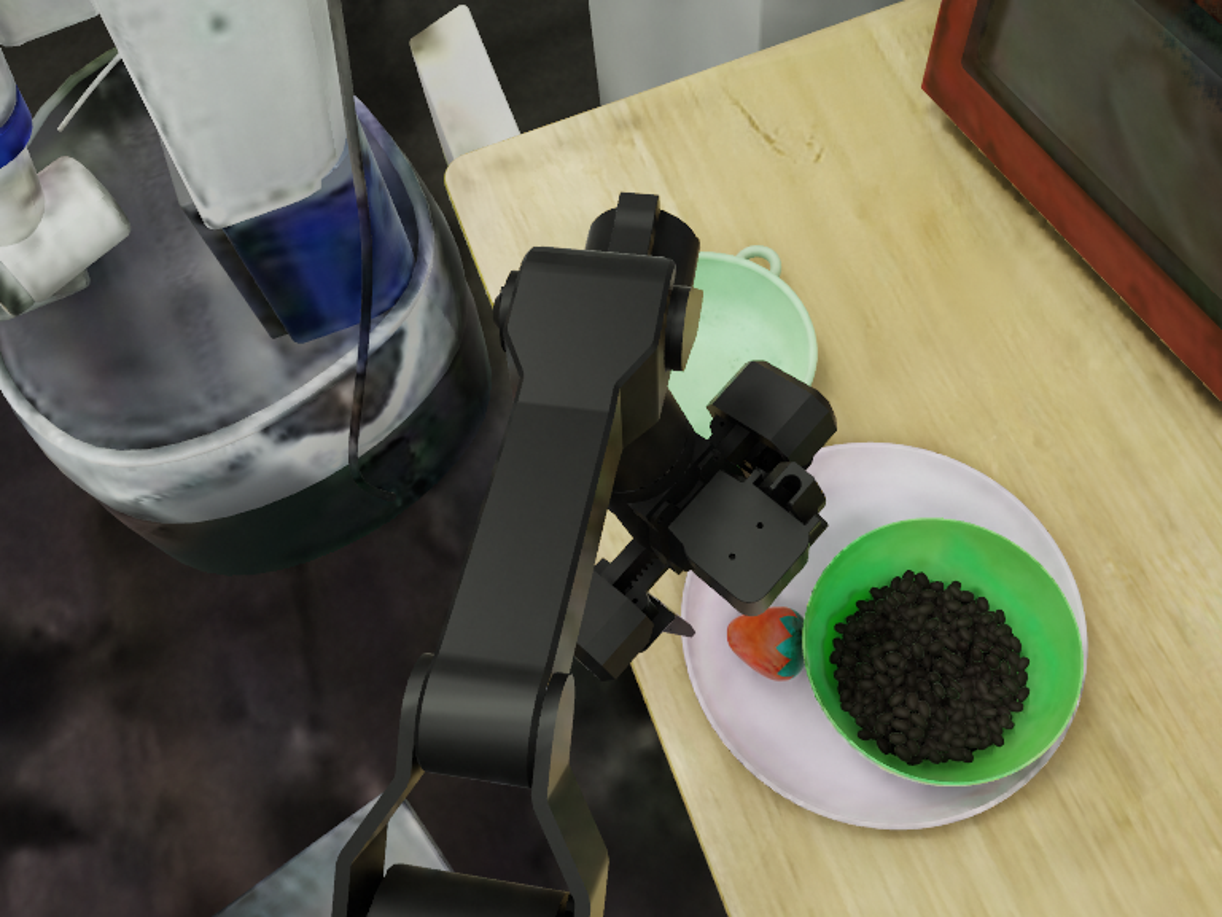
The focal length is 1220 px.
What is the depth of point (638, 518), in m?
0.59
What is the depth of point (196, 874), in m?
1.55
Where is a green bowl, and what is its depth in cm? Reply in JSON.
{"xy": [985, 554], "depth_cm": 73.6}
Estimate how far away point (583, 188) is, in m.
0.94
